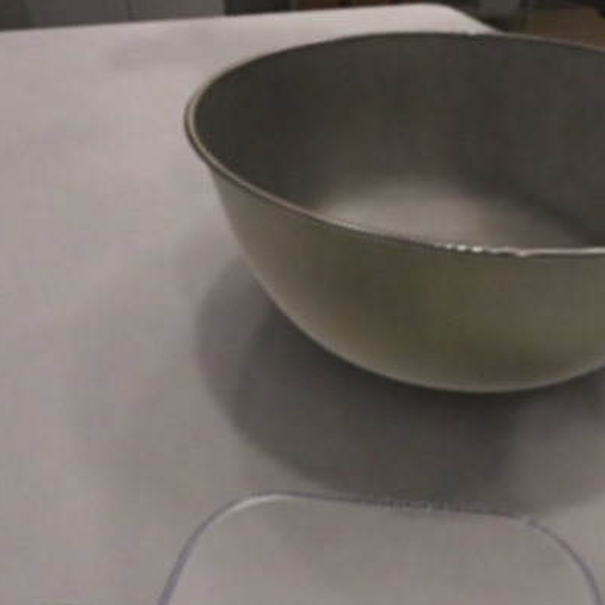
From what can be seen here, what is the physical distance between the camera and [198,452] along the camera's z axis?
8.71 inches

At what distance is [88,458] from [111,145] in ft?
0.936

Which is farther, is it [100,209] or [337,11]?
[337,11]

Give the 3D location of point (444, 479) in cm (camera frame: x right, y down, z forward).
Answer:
(4.9, 6.1, 20.5)

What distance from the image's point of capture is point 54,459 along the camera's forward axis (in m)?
0.222

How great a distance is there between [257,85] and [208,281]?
0.308 feet

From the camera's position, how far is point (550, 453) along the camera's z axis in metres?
0.211

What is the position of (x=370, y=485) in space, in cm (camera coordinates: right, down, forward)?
(2.3, 6.2, 20.5)

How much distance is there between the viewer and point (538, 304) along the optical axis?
16.5 cm

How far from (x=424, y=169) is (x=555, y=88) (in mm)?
77

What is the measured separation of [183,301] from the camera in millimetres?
296

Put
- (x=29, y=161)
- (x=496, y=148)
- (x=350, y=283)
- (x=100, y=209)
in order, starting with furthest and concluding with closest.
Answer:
(x=29, y=161), (x=100, y=209), (x=496, y=148), (x=350, y=283)

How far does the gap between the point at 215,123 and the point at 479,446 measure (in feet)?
0.536

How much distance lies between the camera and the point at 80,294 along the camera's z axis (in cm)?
30.4

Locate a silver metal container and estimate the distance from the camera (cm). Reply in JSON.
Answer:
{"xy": [426, 263], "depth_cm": 16.1}

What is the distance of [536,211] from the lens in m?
0.323

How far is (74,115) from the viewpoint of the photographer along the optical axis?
49.7 cm
